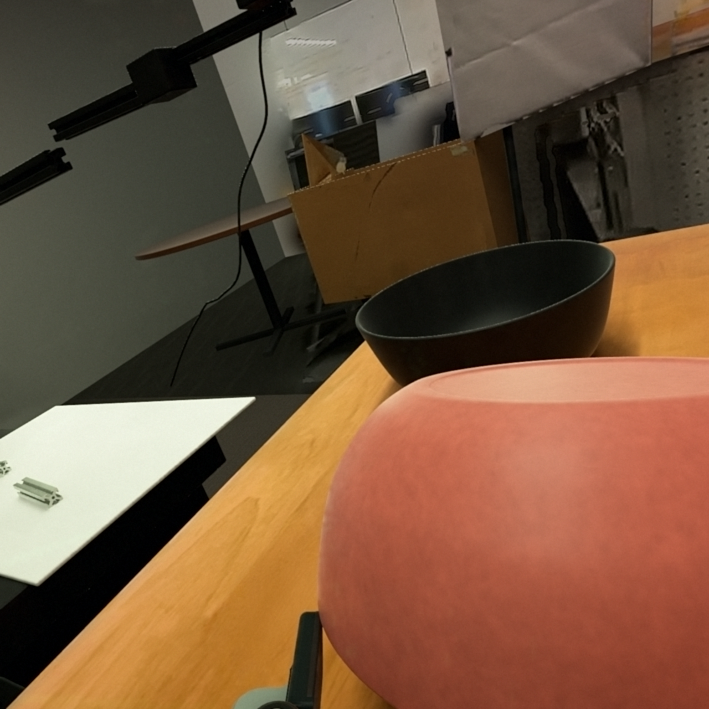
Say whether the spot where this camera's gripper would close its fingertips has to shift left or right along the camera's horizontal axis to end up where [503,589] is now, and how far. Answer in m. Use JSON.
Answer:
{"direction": "right", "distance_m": 0.026}

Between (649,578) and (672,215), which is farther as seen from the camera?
(672,215)

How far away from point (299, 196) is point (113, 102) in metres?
0.914

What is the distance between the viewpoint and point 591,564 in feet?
0.329

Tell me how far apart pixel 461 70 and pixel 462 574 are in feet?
4.542

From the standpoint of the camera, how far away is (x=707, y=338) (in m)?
0.341

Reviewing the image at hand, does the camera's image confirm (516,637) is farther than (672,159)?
No

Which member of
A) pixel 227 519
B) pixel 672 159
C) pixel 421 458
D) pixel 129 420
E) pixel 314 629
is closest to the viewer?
pixel 421 458

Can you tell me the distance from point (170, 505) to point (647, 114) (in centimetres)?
148.1

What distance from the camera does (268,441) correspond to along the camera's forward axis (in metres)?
0.398

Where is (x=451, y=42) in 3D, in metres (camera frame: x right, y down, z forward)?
(0.221, -0.707, 1.270)

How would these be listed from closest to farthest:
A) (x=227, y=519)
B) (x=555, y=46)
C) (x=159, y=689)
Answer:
(x=159, y=689) → (x=227, y=519) → (x=555, y=46)

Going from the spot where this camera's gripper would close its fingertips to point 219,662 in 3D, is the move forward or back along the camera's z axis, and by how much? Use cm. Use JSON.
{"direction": "forward", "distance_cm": 6.2}

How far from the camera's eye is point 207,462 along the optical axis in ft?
1.395

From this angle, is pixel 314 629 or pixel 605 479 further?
pixel 314 629

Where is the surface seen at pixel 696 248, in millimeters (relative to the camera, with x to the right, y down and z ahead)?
(296, -92, 484)

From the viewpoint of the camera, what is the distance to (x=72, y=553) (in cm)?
32.2

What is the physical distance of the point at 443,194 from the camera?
1.441 meters

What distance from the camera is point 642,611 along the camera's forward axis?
0.096 meters

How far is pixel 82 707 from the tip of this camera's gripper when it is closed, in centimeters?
14.3

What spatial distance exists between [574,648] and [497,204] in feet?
4.799

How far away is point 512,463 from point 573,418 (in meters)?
0.017

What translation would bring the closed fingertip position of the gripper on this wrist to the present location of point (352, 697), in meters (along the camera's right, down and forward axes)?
(-0.003, 0.036, 0.030)

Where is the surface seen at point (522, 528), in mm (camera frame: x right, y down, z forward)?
(32, 34, 108)

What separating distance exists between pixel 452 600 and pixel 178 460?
0.316 m

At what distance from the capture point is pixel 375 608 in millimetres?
125

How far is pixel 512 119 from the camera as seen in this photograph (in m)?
1.279
